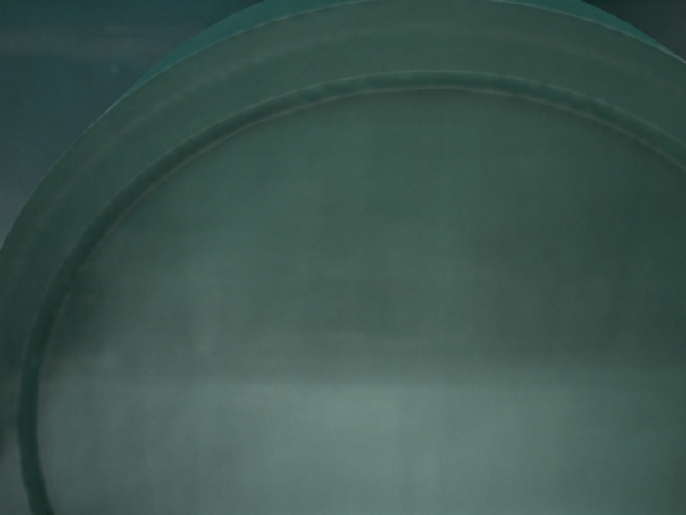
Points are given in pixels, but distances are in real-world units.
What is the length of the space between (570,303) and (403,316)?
1.3 centimetres

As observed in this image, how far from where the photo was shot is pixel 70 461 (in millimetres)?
80

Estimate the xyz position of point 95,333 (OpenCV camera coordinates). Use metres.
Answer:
(-0.019, 0.006, 0.075)

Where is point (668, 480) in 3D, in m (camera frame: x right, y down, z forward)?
(0.027, 0.019, 0.079)

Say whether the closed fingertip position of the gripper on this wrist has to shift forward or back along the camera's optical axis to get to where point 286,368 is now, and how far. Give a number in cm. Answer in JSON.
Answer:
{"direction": "back", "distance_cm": 2.1}

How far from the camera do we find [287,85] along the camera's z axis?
0.065 meters

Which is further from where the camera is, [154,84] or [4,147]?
[4,147]

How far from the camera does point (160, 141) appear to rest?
0.067 m

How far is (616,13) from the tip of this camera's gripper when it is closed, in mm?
69

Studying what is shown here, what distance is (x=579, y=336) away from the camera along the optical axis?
7.4 cm

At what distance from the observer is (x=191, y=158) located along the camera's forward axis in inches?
2.72

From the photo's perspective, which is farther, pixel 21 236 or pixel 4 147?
pixel 4 147

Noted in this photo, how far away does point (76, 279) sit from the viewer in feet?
0.240

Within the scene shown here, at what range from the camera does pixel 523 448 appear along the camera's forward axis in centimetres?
7.8

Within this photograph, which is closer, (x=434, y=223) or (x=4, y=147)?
(x=434, y=223)

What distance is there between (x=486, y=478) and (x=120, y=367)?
0.031m

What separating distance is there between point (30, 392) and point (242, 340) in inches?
0.70

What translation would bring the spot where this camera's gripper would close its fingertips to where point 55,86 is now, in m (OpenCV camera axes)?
(-0.050, -0.039, 0.047)

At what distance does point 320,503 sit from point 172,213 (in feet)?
0.093

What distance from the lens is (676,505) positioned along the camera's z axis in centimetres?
8.0

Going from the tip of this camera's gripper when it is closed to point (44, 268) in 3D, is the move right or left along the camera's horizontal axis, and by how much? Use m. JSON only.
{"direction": "left", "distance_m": 0.030}

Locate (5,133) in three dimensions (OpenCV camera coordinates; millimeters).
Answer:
(-52, -19, 147)

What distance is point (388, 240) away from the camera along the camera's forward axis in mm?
71

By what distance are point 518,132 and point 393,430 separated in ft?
0.087
